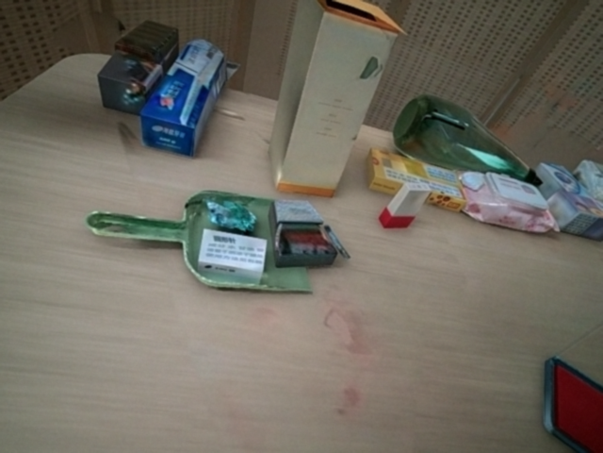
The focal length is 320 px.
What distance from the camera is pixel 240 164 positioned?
416 millimetres

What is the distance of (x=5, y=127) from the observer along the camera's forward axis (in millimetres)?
349

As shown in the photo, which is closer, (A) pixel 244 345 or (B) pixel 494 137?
(A) pixel 244 345

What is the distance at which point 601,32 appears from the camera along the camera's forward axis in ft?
3.337

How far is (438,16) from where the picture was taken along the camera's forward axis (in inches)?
41.58

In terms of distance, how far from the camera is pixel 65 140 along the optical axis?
1.184ft

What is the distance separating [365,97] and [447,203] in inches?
9.00

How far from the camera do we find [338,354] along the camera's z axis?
279 millimetres

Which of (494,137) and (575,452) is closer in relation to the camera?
(575,452)

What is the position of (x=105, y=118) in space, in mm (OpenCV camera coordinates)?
(-250, -137, 404)

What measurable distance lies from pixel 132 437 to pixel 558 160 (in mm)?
1640

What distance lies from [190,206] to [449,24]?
116.5cm

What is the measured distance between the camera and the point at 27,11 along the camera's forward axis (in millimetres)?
645

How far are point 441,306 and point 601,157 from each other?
1399mm

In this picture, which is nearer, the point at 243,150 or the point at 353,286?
the point at 353,286

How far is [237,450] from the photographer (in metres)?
0.215

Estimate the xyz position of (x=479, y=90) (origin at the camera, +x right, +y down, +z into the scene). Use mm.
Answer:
(673, -516, 1206)

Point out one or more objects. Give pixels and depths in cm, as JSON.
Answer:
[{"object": "pink wet wipes pack", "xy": [519, 195], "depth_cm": 47.8}, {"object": "red capped stamp", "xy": [409, 208], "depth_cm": 38.9}, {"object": "yellow box", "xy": [382, 175], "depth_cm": 44.6}, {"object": "small open box", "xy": [309, 248], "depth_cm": 31.5}, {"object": "green bottle", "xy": [451, 146], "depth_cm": 47.8}, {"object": "blue toothpaste box", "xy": [178, 99], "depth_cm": 39.8}]
